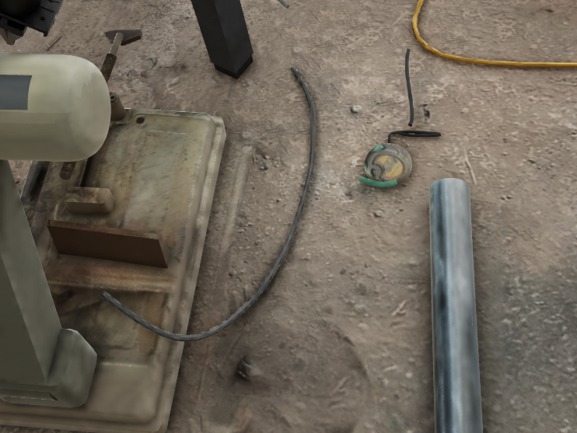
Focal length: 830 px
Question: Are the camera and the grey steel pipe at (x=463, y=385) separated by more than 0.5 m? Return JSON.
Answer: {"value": true}

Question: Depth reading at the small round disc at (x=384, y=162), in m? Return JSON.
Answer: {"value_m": 1.071}

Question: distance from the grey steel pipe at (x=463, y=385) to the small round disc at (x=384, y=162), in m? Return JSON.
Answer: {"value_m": 0.325}

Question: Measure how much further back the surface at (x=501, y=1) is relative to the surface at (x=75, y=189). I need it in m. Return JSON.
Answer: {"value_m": 0.184}

